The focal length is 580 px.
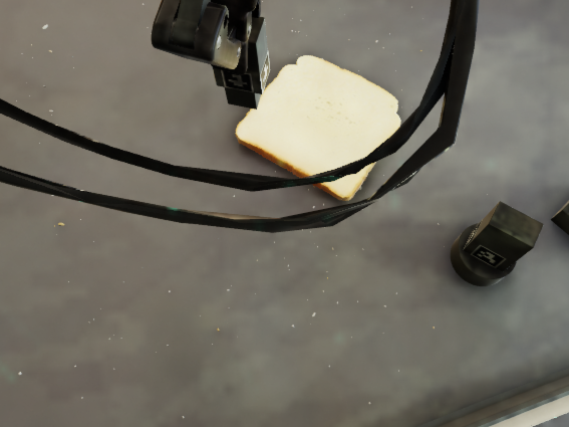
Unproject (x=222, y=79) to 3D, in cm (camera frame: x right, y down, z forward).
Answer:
(-3.9, -8.3, 35.6)

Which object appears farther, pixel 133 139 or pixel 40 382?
pixel 133 139

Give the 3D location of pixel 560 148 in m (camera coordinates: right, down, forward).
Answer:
(0.222, -0.053, 0.467)

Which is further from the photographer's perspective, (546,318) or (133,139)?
(133,139)

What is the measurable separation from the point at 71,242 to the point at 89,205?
31 millimetres

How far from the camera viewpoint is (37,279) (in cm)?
40.1

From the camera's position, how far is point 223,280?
408 mm

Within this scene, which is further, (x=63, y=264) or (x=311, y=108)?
(x=311, y=108)

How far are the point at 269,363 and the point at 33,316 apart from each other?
0.162 metres

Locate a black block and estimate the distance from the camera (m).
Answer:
(511, 233), 0.361 m

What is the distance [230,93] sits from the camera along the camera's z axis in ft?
1.207

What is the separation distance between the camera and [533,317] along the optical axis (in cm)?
41.0

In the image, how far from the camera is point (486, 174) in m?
0.454

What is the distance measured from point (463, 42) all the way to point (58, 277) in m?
0.342

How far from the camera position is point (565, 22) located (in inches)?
20.48

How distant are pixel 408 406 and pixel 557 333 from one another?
119mm

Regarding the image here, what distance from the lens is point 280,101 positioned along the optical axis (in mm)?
457

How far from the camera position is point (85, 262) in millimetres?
408
